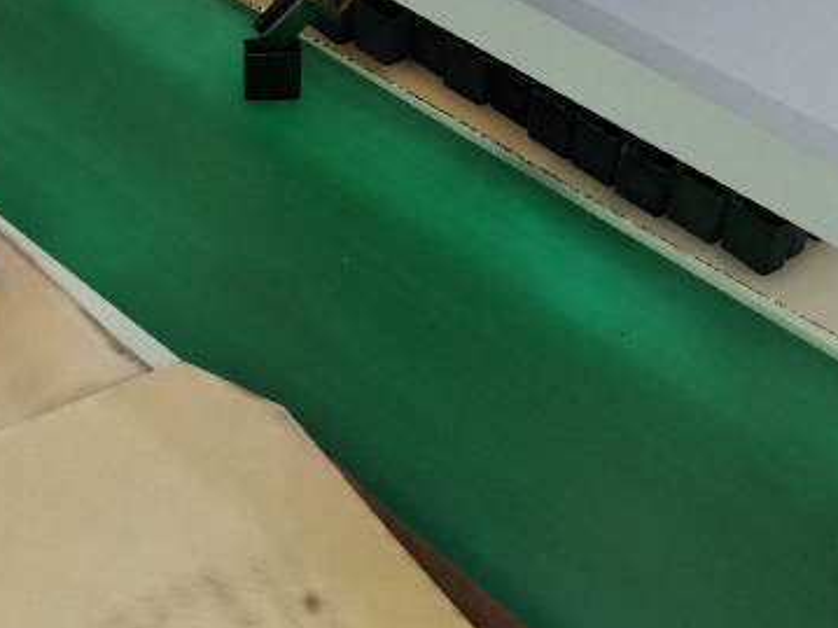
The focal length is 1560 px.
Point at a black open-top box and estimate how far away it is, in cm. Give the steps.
Position in the image: (269, 85)
Edges: (242, 68), (301, 68)
Apparent size = 301 - 242 = 59 px
Physical size ~ 5.4 cm
Depth = focal length * physical size / apparent size = 1560 * 5.4 / 59 = 142.8 cm
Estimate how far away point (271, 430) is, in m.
1.004
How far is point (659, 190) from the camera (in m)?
1.368
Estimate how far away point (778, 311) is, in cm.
130.6
